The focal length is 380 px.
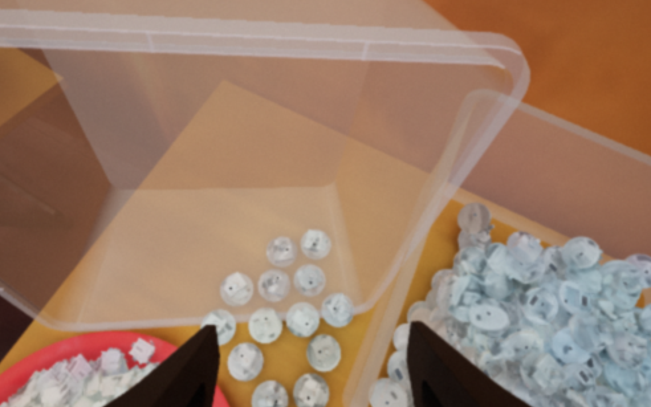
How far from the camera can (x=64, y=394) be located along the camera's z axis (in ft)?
0.965

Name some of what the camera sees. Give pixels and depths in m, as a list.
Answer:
- white disc assembly (239, 358): 0.337 m
- clear plastic bin (163, 159): 0.361 m

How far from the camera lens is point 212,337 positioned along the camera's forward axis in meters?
0.103

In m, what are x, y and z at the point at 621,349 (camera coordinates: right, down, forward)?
(0.254, 0.126, 0.344)

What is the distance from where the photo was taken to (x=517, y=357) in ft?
1.094

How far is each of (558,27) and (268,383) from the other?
37.1cm

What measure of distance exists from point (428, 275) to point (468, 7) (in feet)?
0.841

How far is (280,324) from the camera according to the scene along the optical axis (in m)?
0.363

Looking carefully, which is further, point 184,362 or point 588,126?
point 588,126

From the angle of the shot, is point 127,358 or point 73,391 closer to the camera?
point 73,391

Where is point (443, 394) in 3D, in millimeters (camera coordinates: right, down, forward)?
(24, 40, 82)

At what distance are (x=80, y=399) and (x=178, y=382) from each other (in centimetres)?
29.5

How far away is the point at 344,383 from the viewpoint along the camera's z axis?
0.355 m

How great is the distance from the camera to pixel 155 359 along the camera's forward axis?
0.324 m

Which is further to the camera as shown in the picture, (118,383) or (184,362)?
(118,383)

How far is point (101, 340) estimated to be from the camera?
31.8 cm

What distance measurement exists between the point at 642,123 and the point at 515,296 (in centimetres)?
17.9

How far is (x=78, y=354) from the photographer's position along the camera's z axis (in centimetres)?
30.3
